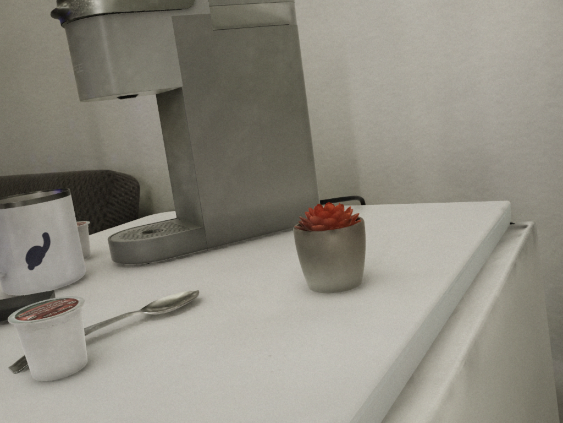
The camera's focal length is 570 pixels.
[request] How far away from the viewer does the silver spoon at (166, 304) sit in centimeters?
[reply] Approximately 49.4cm.
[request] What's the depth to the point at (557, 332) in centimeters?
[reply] Approximately 92.4cm.
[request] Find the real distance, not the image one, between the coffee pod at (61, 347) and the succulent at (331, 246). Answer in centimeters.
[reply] Approximately 21.2cm.
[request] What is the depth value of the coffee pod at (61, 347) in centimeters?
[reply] Approximately 37.5cm.
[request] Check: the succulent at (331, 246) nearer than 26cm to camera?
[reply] No.
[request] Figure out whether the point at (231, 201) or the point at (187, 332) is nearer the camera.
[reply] The point at (187, 332).
